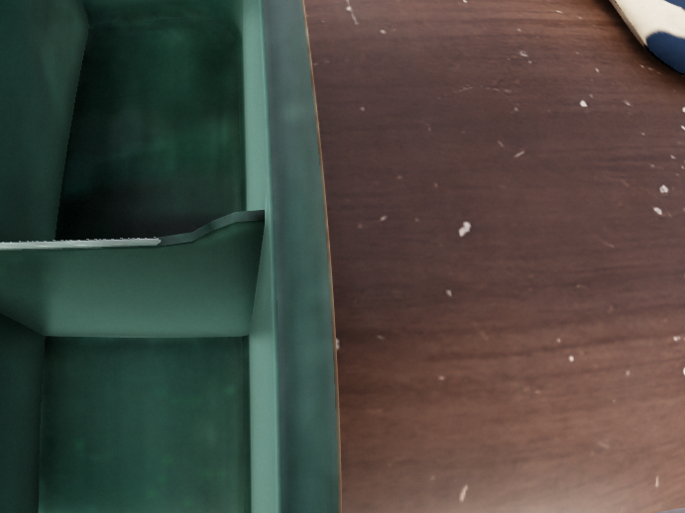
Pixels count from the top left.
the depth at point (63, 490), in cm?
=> 10.9
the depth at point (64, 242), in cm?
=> 6.5
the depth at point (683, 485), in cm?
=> 13.2
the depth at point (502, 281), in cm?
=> 14.5
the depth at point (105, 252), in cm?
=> 6.6
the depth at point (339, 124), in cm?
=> 15.5
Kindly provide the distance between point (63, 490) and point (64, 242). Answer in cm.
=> 8.1
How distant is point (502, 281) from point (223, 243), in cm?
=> 9.9
